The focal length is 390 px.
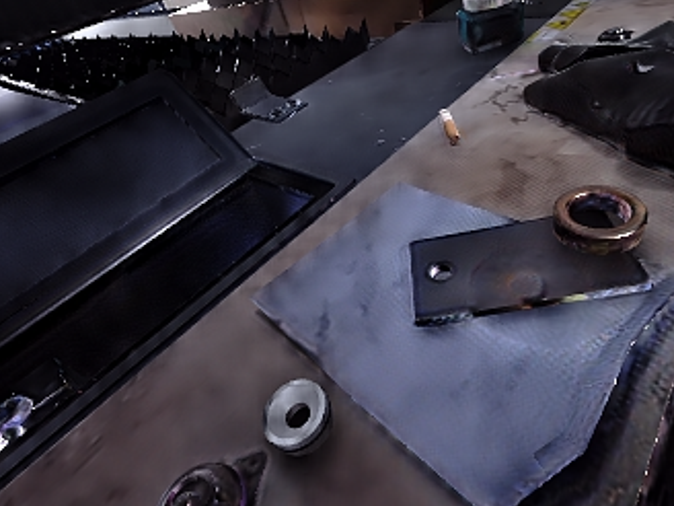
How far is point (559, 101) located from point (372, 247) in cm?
17.2

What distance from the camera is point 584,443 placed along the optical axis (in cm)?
11.0

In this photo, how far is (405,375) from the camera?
0.516 ft

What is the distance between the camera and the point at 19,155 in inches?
14.16

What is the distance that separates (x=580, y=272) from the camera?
0.156 meters

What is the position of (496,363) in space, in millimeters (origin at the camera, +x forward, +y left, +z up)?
(146, -67, -44)

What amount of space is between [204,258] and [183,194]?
6.5cm

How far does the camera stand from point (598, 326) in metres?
0.141

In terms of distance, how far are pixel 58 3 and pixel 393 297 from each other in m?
0.680

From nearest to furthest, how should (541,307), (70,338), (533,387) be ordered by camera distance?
(533,387) < (541,307) < (70,338)

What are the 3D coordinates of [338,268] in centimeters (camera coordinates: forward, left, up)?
(21.7, -0.7, -0.8)

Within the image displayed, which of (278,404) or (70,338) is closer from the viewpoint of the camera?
(278,404)

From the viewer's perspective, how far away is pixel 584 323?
144 millimetres

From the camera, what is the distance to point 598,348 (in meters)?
0.135

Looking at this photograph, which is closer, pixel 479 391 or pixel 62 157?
pixel 479 391

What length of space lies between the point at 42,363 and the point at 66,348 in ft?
0.056

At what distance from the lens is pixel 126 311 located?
0.375 m
